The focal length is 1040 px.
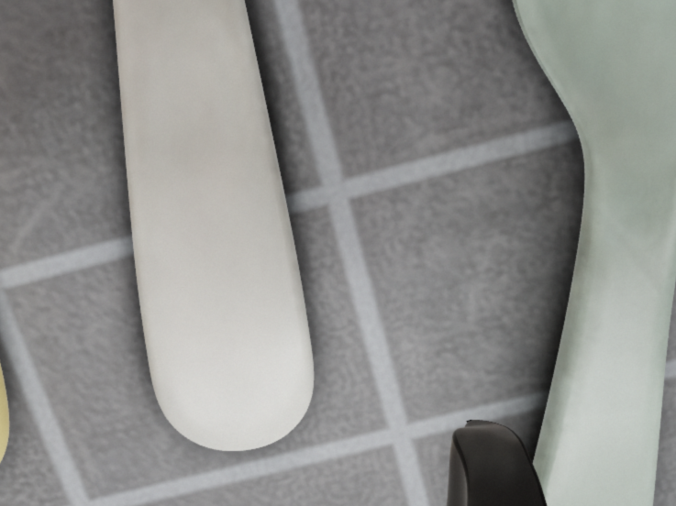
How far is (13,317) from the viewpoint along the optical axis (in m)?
0.139

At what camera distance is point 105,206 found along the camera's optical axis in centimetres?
13.4

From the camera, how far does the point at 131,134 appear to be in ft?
0.406

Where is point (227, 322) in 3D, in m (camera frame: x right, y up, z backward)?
(-0.014, -0.009, -0.135)

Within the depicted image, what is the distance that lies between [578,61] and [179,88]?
4.7 centimetres

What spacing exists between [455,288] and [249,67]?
43mm

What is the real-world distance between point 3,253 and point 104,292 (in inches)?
0.57

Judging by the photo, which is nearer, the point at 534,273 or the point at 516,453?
the point at 516,453

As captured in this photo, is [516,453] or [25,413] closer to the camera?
[516,453]

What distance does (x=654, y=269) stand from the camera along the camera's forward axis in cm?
13.0

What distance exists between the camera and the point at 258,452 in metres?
0.151

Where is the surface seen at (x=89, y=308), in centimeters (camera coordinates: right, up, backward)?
(-3.4, -0.8, -13.9)

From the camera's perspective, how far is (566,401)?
138 mm

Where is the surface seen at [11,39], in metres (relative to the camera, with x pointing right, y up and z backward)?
(-0.040, 0.026, -0.124)

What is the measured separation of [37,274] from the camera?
0.449 ft

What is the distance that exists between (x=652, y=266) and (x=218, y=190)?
5.3 cm

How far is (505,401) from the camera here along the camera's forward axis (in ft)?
0.497

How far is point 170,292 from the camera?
0.132 meters

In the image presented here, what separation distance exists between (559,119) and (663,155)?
1.5 cm
